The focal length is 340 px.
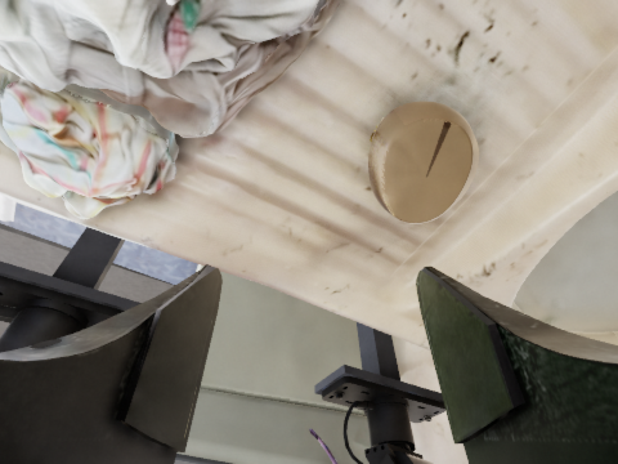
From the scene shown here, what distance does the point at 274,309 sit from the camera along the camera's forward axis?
1065 millimetres

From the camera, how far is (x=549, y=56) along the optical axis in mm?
261

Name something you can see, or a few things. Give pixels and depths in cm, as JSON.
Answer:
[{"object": "round container", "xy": [412, 173], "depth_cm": 25.4}]

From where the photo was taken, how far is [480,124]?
289 millimetres

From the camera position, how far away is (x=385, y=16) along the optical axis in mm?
236

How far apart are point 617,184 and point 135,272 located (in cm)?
181.7

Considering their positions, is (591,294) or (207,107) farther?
(591,294)

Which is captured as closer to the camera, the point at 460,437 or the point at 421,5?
the point at 460,437

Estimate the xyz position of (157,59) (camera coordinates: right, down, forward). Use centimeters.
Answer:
(-7.4, -8.4, 16.7)

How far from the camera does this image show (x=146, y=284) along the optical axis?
1.757 m

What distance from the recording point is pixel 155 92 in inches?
8.14

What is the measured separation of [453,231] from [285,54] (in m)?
0.244

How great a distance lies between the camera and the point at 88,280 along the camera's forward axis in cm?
39.3

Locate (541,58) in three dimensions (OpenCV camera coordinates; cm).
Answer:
(17.6, -13.1, 26.1)

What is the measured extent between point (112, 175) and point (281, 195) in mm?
138

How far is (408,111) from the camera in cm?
24.2

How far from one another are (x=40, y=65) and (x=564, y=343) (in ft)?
0.817

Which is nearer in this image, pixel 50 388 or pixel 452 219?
pixel 50 388
